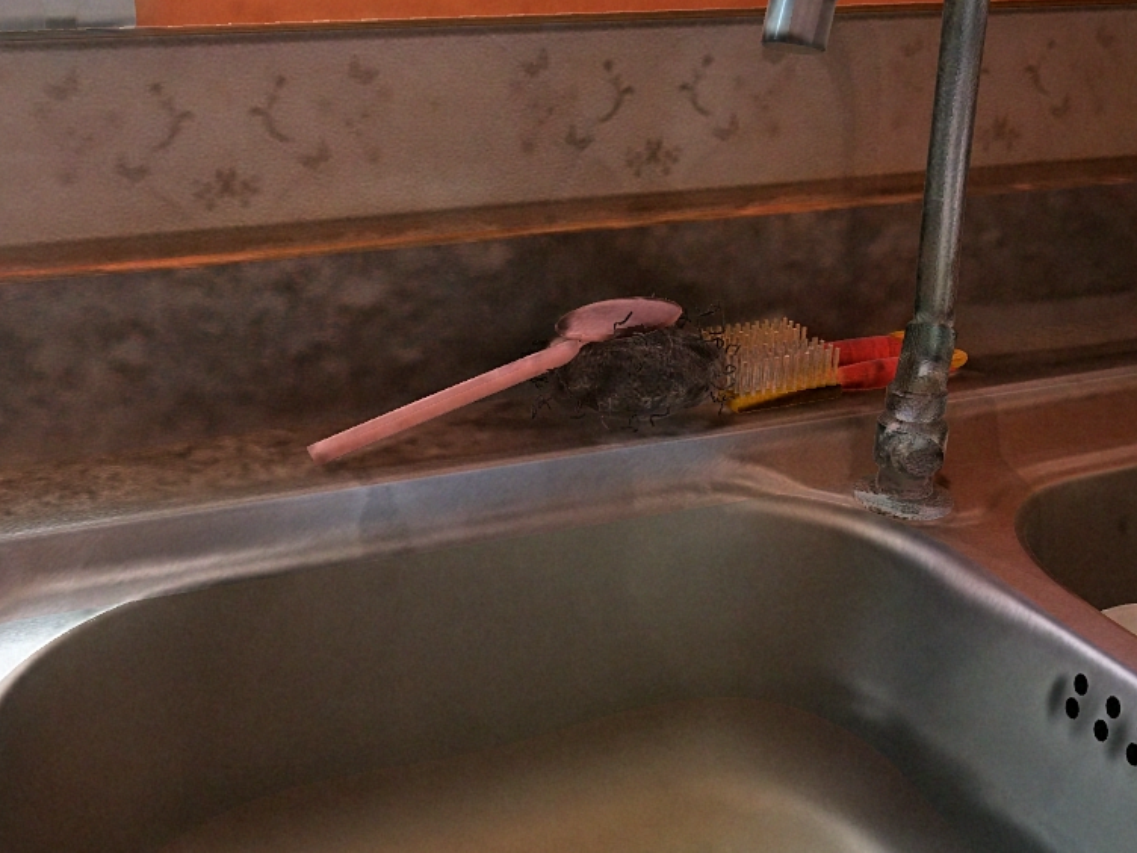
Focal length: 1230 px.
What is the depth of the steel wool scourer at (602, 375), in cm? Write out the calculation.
Real span ~ 9.6 cm
Edge pixels: (535, 385), (727, 358)
Apparent span = sqrt((727 - 535)**2 + (385 - 358)**2) = 194 px
Depth = focal length * real span / apparent span = 1230 * 9.6 / 194 = 60.9 cm
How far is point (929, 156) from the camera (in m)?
0.546
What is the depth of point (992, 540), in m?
0.551
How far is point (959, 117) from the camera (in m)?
0.532
